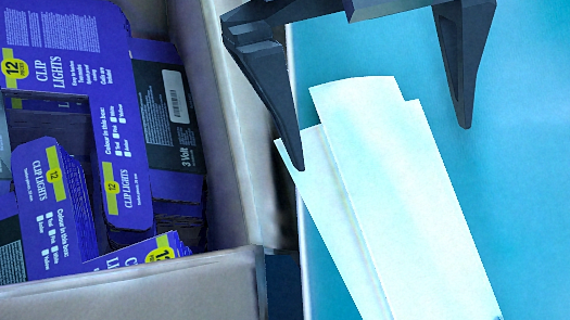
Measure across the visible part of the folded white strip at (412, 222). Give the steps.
Real size ≈ 7.4 cm
Edge pixels: (330, 254), (459, 204)
Apparent size = √((459 − 330)² + (254 − 204)²) = 138 px
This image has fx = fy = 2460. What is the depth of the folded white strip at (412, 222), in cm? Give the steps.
Distance from the camera = focal length × real size ÷ apparent size = 2460 × 7.4 ÷ 138 = 131.9 cm
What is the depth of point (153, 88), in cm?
169.1
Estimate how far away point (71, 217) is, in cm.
154.4
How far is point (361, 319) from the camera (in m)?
1.235
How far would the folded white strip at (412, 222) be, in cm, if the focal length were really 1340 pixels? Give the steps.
Distance from the camera = focal length × real size ÷ apparent size = 1340 × 7.4 ÷ 138 = 71.9 cm
